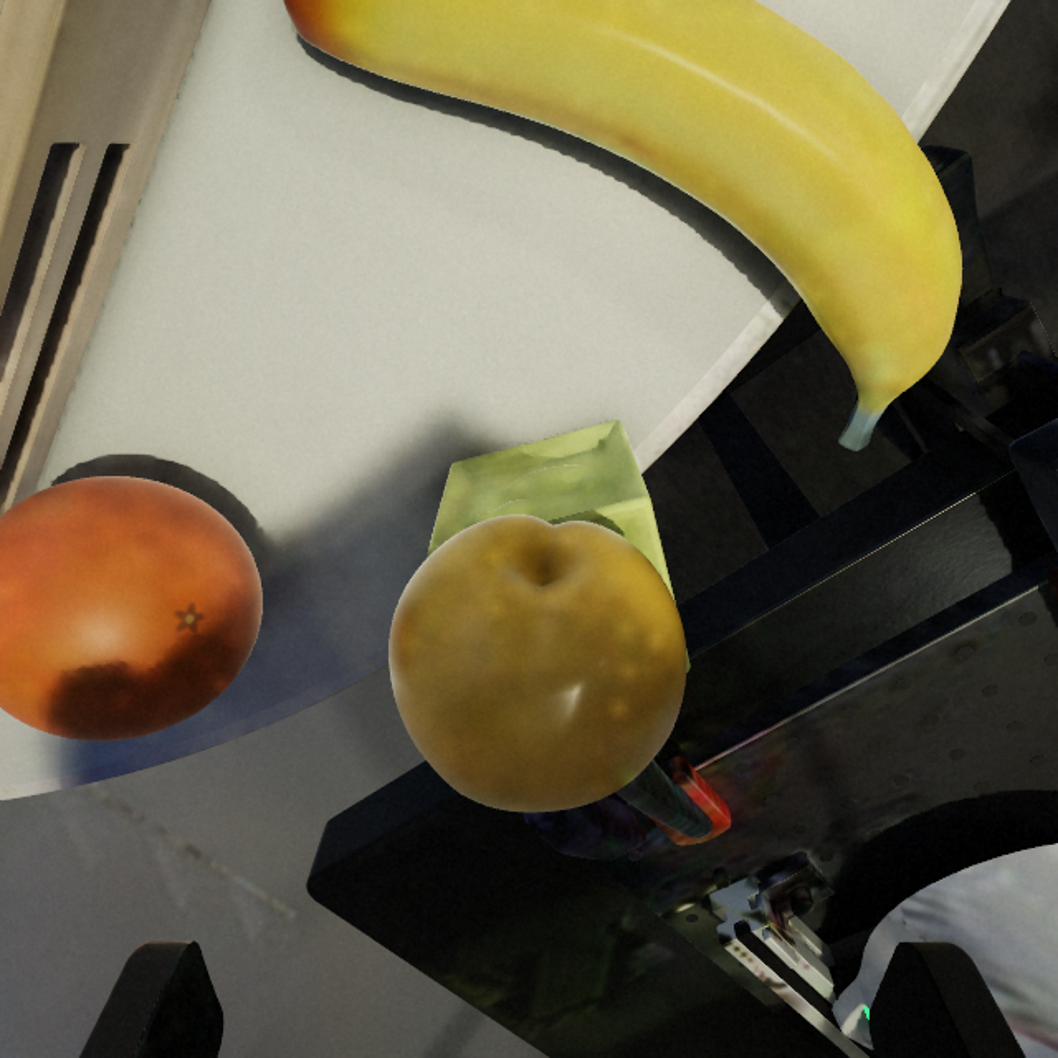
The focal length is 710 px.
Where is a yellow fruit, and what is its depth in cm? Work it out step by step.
Location: (538, 614)
Endpoints: (388, 662), (686, 662)
Span in pixels = 686 - 388 = 298 px
True span: about 5.6 cm
Distance from the camera = focal length * true span / span in pixels = 710 * 5.6 / 298 = 13.3 cm
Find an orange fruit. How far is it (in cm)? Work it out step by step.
Location: (151, 592)
Endpoints: (131, 478), (131, 738)
Span in pixels = 738 - 478 = 260 px
True span: about 6.7 cm
Distance from the camera = focal length * true span / span in pixels = 710 * 6.7 / 260 = 18.3 cm
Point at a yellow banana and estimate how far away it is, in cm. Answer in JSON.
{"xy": [807, 176], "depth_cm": 14.0}
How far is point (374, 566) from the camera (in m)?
0.232
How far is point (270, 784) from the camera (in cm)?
106.5
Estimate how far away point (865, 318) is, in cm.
16.2
